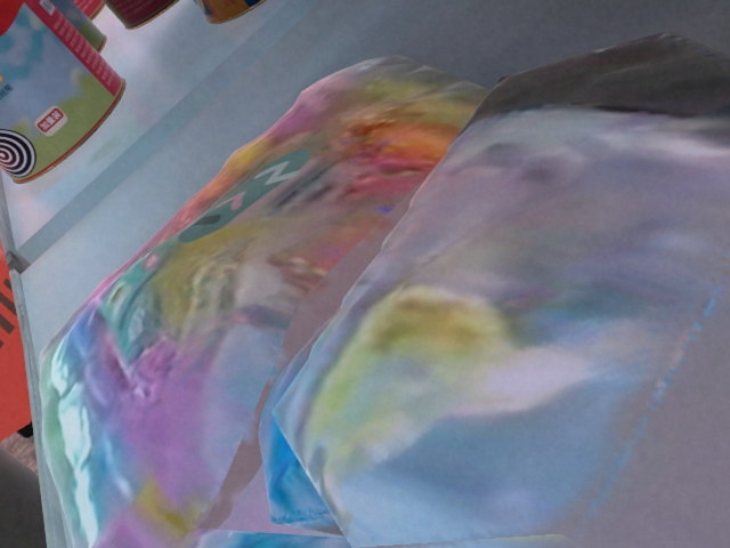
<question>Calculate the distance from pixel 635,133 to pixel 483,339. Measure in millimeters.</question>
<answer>66</answer>
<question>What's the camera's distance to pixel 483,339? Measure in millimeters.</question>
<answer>206</answer>
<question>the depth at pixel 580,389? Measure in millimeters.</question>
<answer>185</answer>
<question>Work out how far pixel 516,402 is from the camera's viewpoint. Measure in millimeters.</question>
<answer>191</answer>
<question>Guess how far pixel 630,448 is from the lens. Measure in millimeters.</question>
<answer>175</answer>
